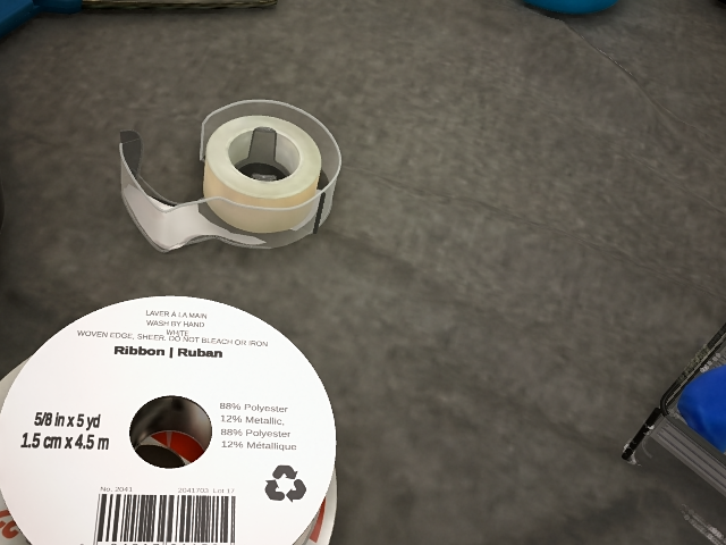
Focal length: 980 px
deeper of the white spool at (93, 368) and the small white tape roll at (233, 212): The small white tape roll
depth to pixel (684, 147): 44.5 cm
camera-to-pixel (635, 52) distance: 48.5 cm
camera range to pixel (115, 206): 36.4 cm
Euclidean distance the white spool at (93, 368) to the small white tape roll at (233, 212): 11.5 cm
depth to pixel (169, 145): 38.6 cm
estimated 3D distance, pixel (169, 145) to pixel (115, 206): 3.8 cm
